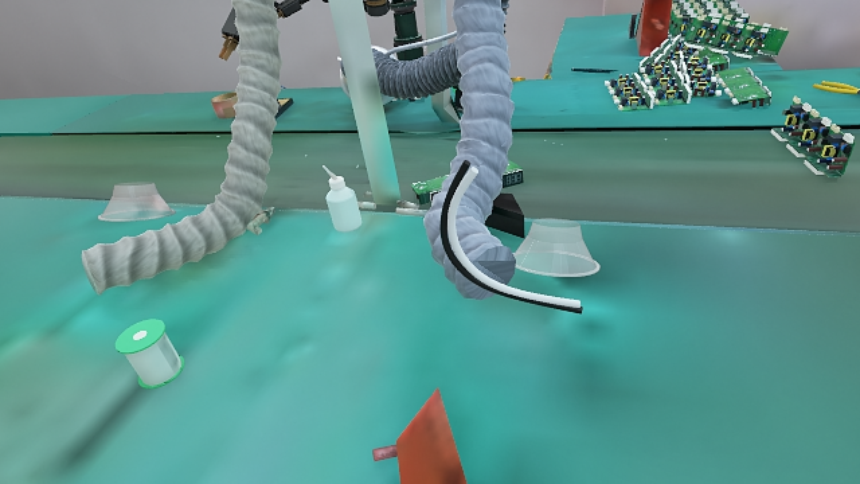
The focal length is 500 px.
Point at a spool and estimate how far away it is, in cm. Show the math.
Location: (141, 339)
Edges: (133, 325), (167, 382)
Apparent span = sqrt((167 - 133)^2 + (382 - 325)^2) = 66 px
Real span ≈ 8.5 cm
Depth = focal length * real span / apparent span = 500 * 8.5 / 66 = 64.4 cm
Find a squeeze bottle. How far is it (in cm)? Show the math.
Location: (343, 207)
Edges: (335, 174), (349, 231)
Apparent span = sqrt((349 - 335)^2 + (231 - 174)^2) = 59 px
Real span ≈ 10.4 cm
Depth = focal length * real span / apparent span = 500 * 10.4 / 59 = 88.1 cm
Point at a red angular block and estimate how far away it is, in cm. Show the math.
Location: (432, 437)
Edges: (373, 458), (452, 435)
Apparent span = sqrt((452 - 373)^2 + (458 - 435)^2) = 82 px
Real span ≈ 8.0 cm
Depth = focal length * real span / apparent span = 500 * 8.0 / 82 = 48.8 cm
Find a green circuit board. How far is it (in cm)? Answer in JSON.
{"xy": [832, 160], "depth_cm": 82.9}
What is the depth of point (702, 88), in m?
1.186
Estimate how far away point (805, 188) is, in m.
0.834
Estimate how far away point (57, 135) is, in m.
1.609
